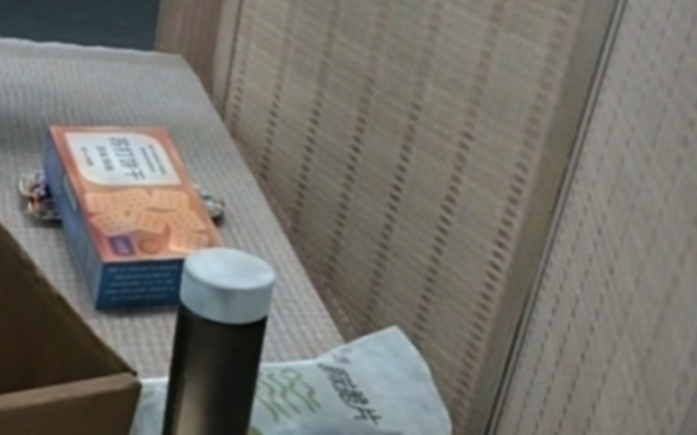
Query: Distance of point (485, 412) from the lens?
(A) 234 cm (B) 110 cm
Result: (B)
Query: closer one? the dark brown bottle near (196, 393) / the orange cookie box near (107, 205)
(A) the orange cookie box (B) the dark brown bottle
Result: (B)
Query: From the camera, how far is point (64, 197)?
(A) 163 cm (B) 47 cm (C) 25 cm (D) 88 cm
Result: (D)
Query: Point (694, 285) closer than 40 cm to the lens?
(A) Yes (B) No
Result: (B)
